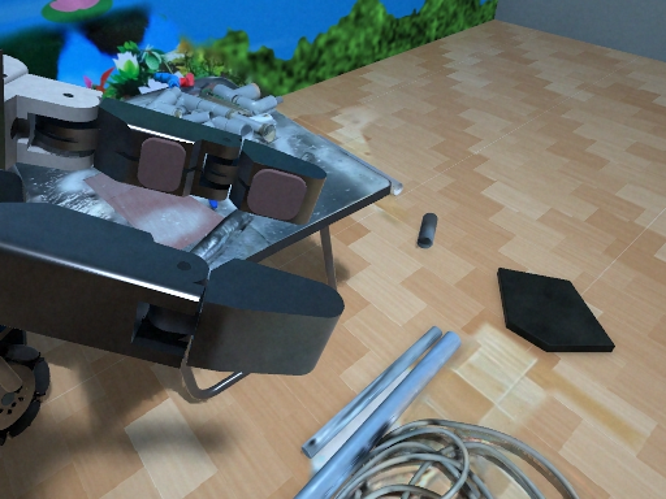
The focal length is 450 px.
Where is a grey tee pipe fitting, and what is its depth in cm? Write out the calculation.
Pixel: (249, 91)
Endpoints: (214, 93), (259, 92)
Apparent size = √((259 − 214)² + (93 − 92)²) = 45 px
Real size ≈ 8.4 cm
Depth = focal length × real size ÷ apparent size = 450 × 8.4 ÷ 45 = 84.0 cm
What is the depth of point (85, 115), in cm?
22.9
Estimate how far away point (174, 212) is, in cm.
60.5
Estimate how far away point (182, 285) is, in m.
0.150
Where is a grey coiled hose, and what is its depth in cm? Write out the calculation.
Pixel: (364, 473)
Endpoints: (456, 421), (456, 493)
Apparent size = 493 − 421 = 72 px
Real size ≈ 9.9 cm
Depth = focal length × real size ÷ apparent size = 450 × 9.9 ÷ 72 = 61.9 cm
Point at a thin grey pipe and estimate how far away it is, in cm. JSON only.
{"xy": [355, 407], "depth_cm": 68.5}
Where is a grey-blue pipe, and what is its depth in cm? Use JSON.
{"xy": [381, 419], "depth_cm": 66.1}
